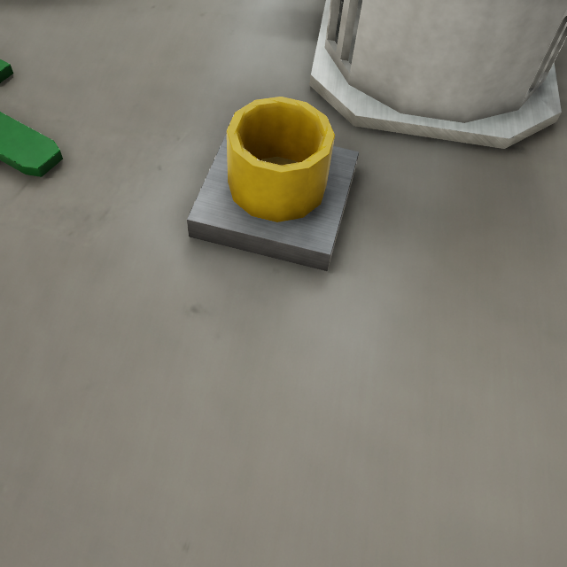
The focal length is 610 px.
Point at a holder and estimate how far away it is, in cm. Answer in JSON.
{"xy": [274, 179], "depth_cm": 23.7}
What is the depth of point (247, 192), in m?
0.250
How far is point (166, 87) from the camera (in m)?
0.319
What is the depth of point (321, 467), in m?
0.215
